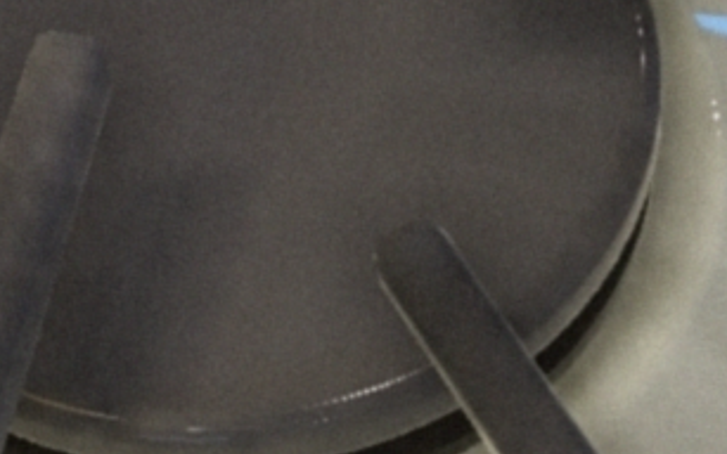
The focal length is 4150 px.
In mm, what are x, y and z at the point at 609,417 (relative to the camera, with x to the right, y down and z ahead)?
(22, 17, 374)

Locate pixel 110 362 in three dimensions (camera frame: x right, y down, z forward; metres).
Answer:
(-0.022, 0.012, 0.363)

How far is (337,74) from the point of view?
1.246 ft

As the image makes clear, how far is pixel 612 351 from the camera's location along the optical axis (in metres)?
0.378

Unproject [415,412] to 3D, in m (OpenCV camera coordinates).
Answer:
(0.005, 0.016, 0.362)

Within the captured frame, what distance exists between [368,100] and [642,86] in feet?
0.082

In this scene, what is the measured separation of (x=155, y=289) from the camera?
36.7 cm

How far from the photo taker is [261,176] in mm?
374

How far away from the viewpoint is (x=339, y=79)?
379mm

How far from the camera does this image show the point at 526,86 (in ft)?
1.241

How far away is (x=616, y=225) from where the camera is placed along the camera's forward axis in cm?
37.0

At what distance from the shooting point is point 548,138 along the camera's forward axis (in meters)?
0.375

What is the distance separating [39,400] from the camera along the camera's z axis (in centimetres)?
36.1
